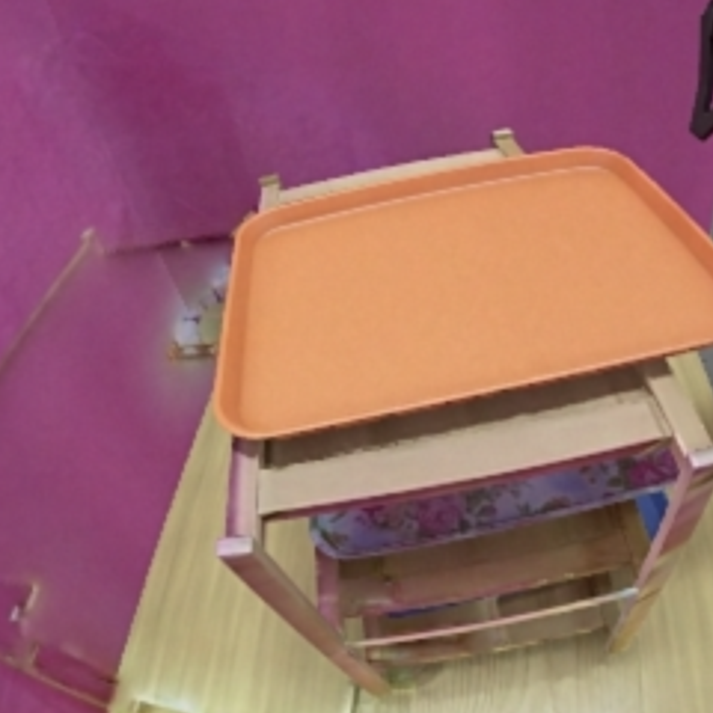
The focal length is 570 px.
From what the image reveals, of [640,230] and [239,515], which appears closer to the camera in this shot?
[239,515]

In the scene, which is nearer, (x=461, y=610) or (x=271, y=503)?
(x=271, y=503)

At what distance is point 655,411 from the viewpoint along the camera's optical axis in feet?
0.79

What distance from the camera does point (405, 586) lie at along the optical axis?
0.34 meters

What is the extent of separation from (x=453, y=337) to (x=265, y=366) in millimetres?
103

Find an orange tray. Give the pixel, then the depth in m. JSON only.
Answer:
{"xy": [334, 295], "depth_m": 0.344}

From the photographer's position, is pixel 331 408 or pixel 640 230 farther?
pixel 640 230

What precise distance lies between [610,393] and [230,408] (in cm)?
18.9

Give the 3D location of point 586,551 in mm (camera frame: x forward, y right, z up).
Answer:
(333, 150, -125)

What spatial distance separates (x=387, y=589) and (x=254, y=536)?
146 millimetres

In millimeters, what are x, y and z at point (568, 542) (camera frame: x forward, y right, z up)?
(341, 140, -120)

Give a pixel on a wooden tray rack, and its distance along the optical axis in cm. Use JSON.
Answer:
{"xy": [313, 476], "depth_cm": 25.5}

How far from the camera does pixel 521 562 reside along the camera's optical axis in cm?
33.8

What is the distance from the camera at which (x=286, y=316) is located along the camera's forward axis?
1.113 feet

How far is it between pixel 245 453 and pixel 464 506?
0.17 meters

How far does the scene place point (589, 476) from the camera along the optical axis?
367 mm

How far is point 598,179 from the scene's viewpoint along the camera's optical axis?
386 millimetres

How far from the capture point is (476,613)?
454 mm

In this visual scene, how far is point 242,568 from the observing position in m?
0.23
